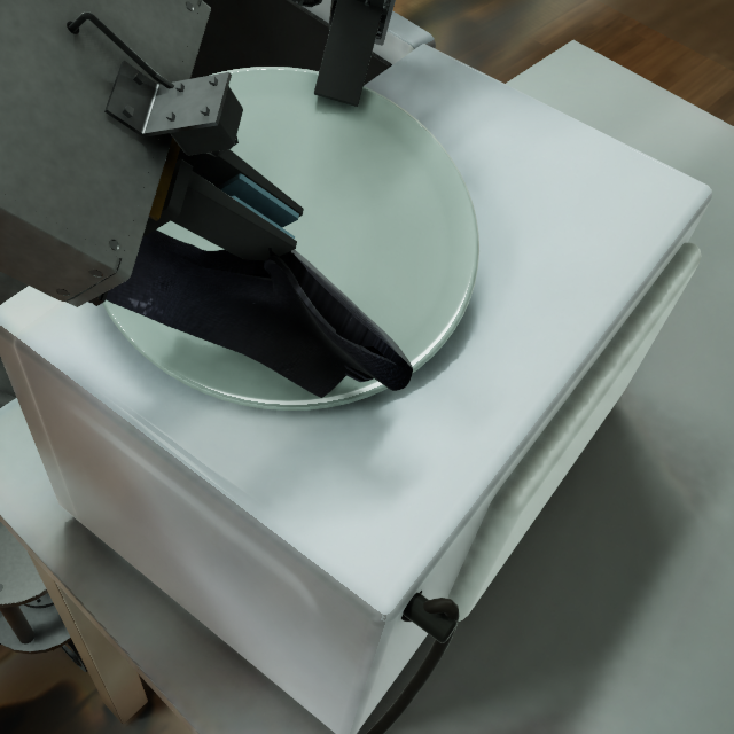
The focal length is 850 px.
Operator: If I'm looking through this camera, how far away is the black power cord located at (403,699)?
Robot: 19.1 in
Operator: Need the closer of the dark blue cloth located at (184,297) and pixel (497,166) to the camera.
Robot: The dark blue cloth located at (184,297)
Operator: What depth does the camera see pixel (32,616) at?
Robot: 44.8 in
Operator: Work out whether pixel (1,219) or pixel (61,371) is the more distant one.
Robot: Pixel (61,371)
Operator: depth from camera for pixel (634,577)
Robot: 28.7 in
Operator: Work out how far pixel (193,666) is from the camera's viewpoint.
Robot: 25.4 in
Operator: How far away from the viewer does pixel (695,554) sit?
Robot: 29.4 in
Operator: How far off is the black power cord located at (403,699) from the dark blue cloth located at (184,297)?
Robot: 10.2 in
